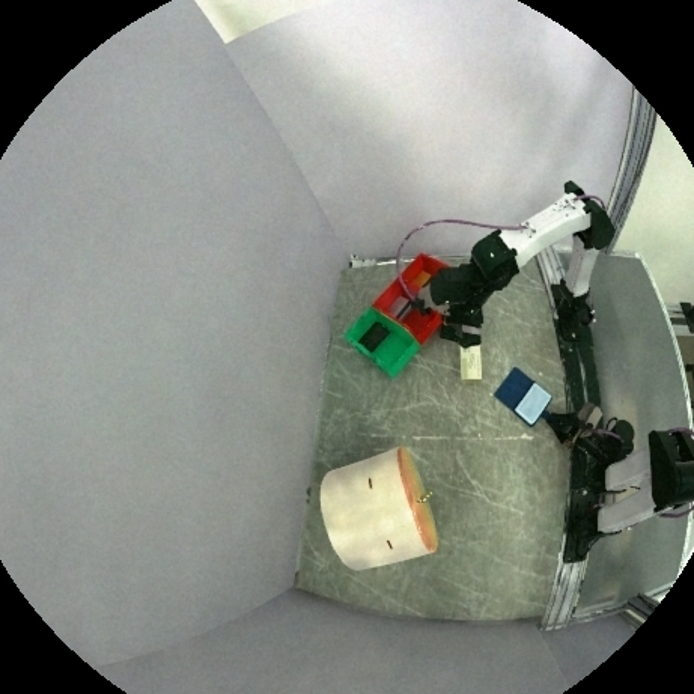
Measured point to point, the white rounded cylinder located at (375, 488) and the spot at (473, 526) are thirty-four centimetres apart.
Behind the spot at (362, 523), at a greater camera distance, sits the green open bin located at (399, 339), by forty-two centimetres.
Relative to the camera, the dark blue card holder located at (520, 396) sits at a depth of sixty-two centimetres.
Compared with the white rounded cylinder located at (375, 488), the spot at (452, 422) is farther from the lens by twenty-four centimetres.
